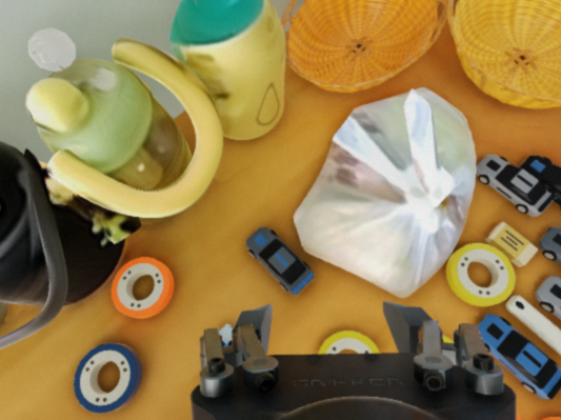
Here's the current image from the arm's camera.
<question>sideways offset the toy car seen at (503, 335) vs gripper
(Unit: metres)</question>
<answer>0.144 metres right.</answer>
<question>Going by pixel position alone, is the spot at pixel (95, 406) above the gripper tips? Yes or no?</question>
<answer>No.</answer>
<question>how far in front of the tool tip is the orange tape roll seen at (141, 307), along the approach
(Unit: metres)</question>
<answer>About 0.091 metres along the axis.</answer>
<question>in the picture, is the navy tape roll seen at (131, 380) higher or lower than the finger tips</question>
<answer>The navy tape roll seen at (131, 380) is lower in the picture.</answer>
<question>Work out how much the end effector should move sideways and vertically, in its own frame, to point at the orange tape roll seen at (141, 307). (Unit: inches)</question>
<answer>Go 6.0 inches left and 1.3 inches down.</answer>
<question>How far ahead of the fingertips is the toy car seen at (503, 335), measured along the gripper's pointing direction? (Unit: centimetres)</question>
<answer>Estimated 8.1 centimetres.</answer>
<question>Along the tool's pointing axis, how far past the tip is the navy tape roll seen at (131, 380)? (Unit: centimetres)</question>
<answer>Roughly 6.8 centimetres ahead of the tips.</answer>
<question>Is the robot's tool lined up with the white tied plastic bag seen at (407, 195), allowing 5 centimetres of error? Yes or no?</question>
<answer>no</answer>
